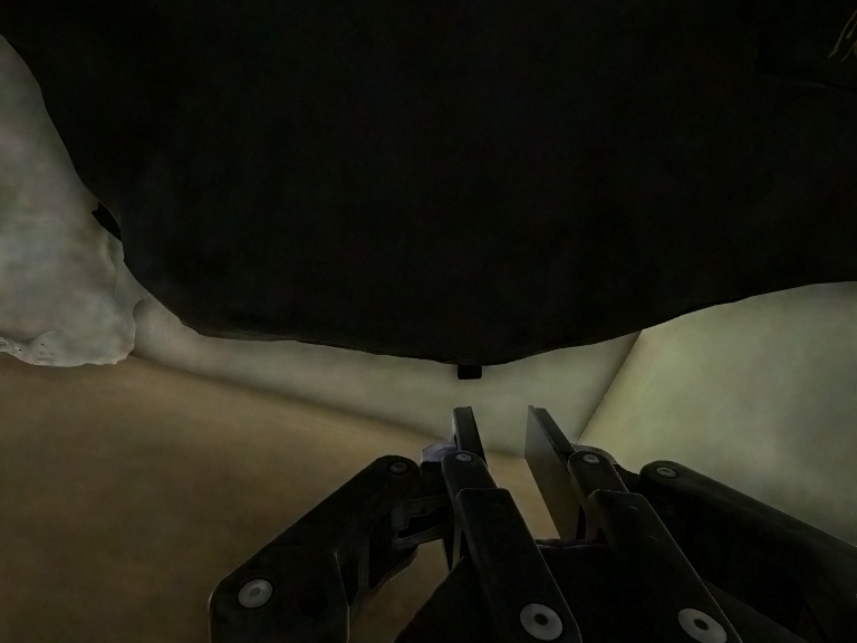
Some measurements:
1. To aim at the spot at pixel (22, 164), where should the TCP go, across and up or down?
174 mm left / 99 mm up.
2. The spot at pixel (230, 422) — left of the gripper or not? True or false?
True.
3. How far is the fingertip position from the spot at pixel (578, 419)?
83 mm.
